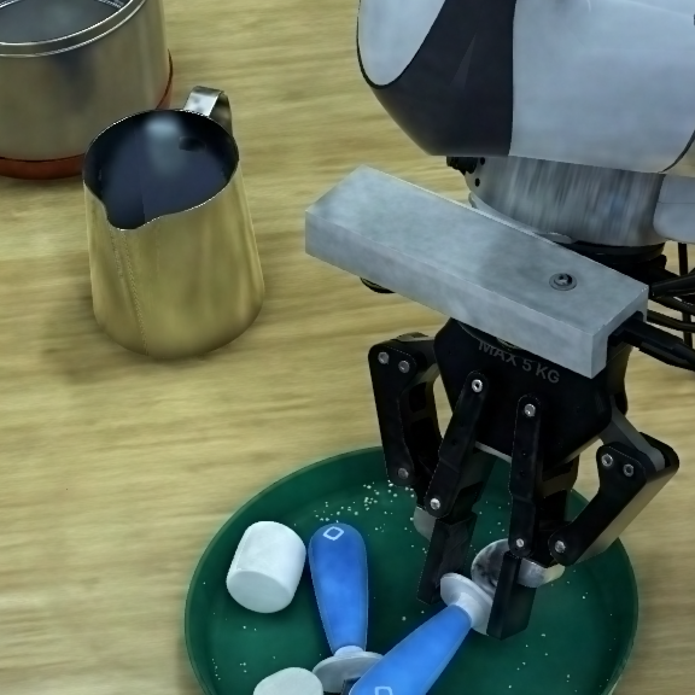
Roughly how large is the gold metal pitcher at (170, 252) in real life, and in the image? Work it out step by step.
Real size ~ 11.1 cm
Endpoints: (143, 111), (190, 356)
Size in pixels = sqrt((190 - 143)**2 + (356 - 111)**2) = 249 px
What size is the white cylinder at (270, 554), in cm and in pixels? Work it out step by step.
Real size ~ 3.8 cm
Endpoints: (252, 610), (281, 523)
Size in pixels = sqrt((281 - 252)**2 + (610 - 523)**2) = 92 px
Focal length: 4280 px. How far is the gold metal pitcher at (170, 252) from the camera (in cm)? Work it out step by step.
Depth = focal length * real size / size in pixels = 4280 * 11.1 / 249 = 190.8 cm
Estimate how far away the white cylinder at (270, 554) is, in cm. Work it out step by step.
Depth = focal length * real size / size in pixels = 4280 * 3.8 / 92 = 176.8 cm
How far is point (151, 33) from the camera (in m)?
1.967
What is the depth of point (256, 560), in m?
1.768
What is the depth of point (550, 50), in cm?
149.1
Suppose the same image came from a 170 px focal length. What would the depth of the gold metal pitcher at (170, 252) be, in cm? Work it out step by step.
Depth = focal length * real size / size in pixels = 170 * 11.1 / 249 = 7.6 cm
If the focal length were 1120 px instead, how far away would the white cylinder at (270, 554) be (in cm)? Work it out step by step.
Depth = focal length * real size / size in pixels = 1120 * 3.8 / 92 = 46.3 cm
